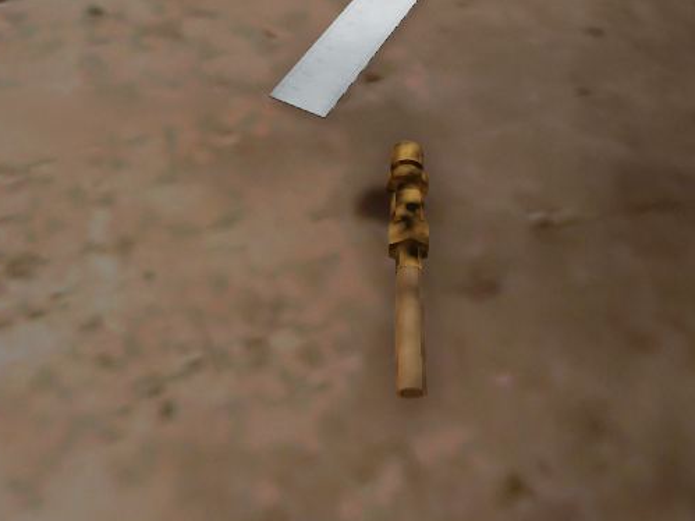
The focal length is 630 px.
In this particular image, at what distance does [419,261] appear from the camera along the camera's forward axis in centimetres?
23.3

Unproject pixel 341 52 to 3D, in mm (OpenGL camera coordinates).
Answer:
(1, 99, -311)

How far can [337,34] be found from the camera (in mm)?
318

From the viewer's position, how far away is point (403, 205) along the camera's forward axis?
0.244m

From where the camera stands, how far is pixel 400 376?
20.8cm

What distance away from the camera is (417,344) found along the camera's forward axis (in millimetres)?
212

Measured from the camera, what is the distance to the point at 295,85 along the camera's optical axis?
29.9cm

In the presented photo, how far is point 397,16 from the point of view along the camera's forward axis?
32.5 cm

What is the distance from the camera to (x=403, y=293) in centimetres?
22.4

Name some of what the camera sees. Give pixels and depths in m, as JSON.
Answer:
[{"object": "brass fitting", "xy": [408, 194], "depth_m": 0.246}]
